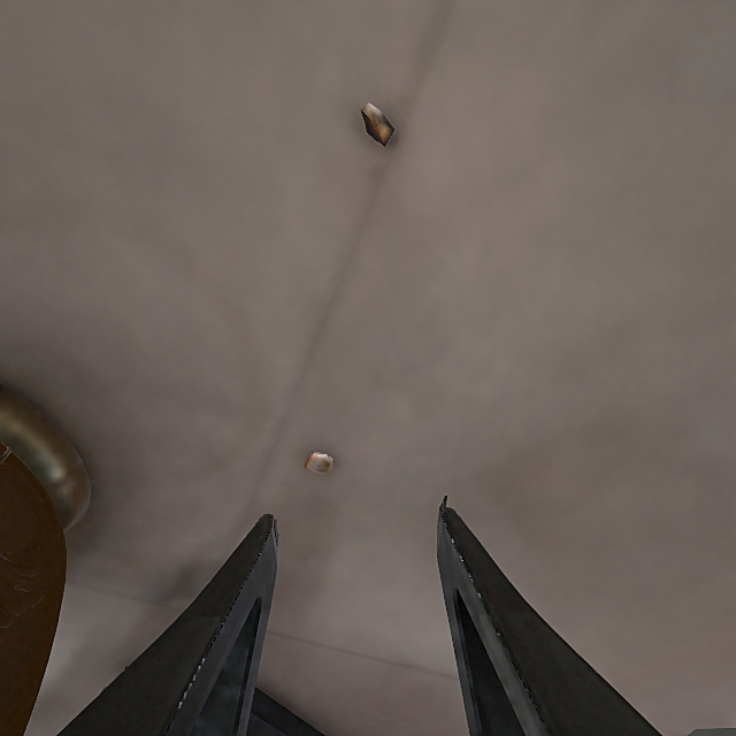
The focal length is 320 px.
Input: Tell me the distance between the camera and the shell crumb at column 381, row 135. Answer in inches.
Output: 3.2
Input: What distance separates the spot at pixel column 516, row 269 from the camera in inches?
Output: 3.9
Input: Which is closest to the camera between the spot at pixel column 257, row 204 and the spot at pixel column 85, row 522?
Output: spot at pixel column 257, row 204
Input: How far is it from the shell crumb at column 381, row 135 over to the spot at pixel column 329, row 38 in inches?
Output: 0.9
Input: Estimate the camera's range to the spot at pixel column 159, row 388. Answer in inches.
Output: 4.7
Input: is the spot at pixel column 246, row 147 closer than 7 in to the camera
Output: Yes.
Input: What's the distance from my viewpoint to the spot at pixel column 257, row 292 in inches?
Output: 4.1
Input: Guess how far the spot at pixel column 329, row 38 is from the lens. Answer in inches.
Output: 3.0
